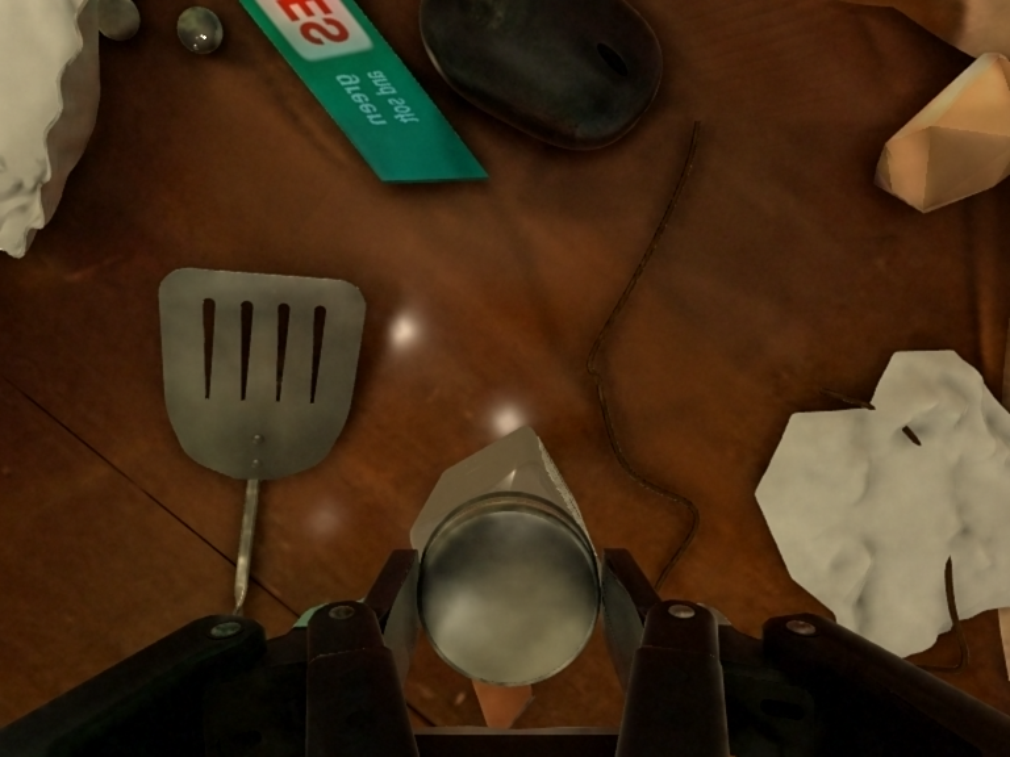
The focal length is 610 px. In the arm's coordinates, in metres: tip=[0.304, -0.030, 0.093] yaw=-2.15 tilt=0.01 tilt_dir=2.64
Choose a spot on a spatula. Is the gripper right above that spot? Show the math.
Spatula: pixel (254, 454)
Going straight down, the gripper lands at: (506, 493)
Error right in the picture ≈ -0.101 m
Error up in the picture ≈ 0.016 m
Picture right, in the arm's axes = (cos(yaw), sin(yaw)) = (cos(-2.15), sin(-2.15)) = (-0.547, -0.837)
Picture up, in the arm's axes = (-sin(yaw), cos(yaw)) = (0.837, -0.547)
Move = error right × picture right + error up × picture up = -0.101 × (-0.547, -0.837) + 0.016 × (0.837, -0.547) = (0.069, 0.076) m
Target = tip + move = (0.304, -0.030) + (0.069, 0.076) = (0.373, 0.046) m
Length of the move = √(0.069² + 0.076²) = 0.103 m
Lined up (within 0.02 m)? 0.103 ≥ 0.02, so no
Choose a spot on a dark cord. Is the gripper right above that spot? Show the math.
Dark cord: pixel (641, 266)
Going straight down, the gripper lands at: (506, 493)
Error right in the picture ≈ 0.055 m
Error up in the picture ≈ 0.091 m
Picture right, in the arm's axes = (cos(yaw), sin(yaw)) = (cos(-2.15), sin(-2.15)) = (-0.547, -0.837)
Picture up, in the arm's axes = (-sin(yaw), cos(yaw)) = (0.837, -0.547)
Move = error right × picture right + error up × picture up = 0.055 × (-0.547, -0.837) + 0.091 × (0.837, -0.547) = (0.046, -0.096) m
Target = tip + move = (0.304, -0.030) + (0.046, -0.096) = (0.350, -0.126) m
Length of the move = √(0.046² + (-0.096)²) = 0.106 m
Lined up (within 0.02 m)? 0.106 ≥ 0.02, so no
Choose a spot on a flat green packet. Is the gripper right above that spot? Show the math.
Flat green packet: pixel (395, 99)
Going straight down, the gripper lands at: (506, 493)
Error right in the picture ≈ -0.042 m
Error up in the picture ≈ 0.154 m
Picture right, in the arm's axes = (cos(yaw), sin(yaw)) = (cos(-2.15), sin(-2.15)) = (-0.547, -0.837)
Picture up, in the arm's axes = (-sin(yaw), cos(yaw)) = (0.837, -0.547)
Move = error right × picture right + error up × picture up = -0.042 × (-0.547, -0.837) + 0.154 × (0.837, -0.547) = (0.152, -0.049) m
Target = tip + move = (0.304, -0.030) + (0.152, -0.049) = (0.456, -0.079) m
Length of the move = √(0.152² + (-0.049)²) = 0.160 m
Lined up (within 0.02 m)? 0.160 ≥ 0.02, so no
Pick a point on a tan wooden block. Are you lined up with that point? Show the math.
Tan wooden block: pixel (955, 136)
Going straight down, the gripper lands at: (506, 493)
Error right in the picture ≈ 0.159 m
Error up in the picture ≈ 0.134 m
Picture right, in the arm's axes = (cos(yaw), sin(yaw)) = (cos(-2.15), sin(-2.15)) = (-0.547, -0.837)
Picture up, in the arm's axes = (-sin(yaw), cos(yaw)) = (0.837, -0.547)
Move = error right × picture right + error up × picture up = 0.159 × (-0.547, -0.837) + 0.134 × (0.837, -0.547) = (0.025, -0.206) m
Target = tip + move = (0.304, -0.030) + (0.025, -0.206) = (0.329, -0.236) m
Length of the move = √(0.025² + (-0.206)²) = 0.208 m
Lined up (within 0.02 m)? 0.208 ≥ 0.02, so no
